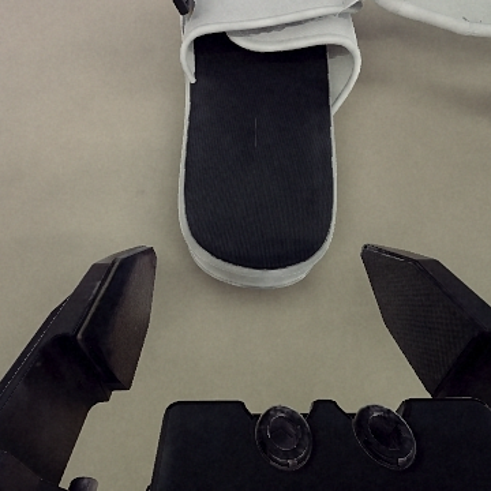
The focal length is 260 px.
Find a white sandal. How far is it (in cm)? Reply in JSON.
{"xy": [246, 152], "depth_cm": 13.8}
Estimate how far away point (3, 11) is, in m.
0.221
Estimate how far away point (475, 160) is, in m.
0.164
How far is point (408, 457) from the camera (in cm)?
2.4
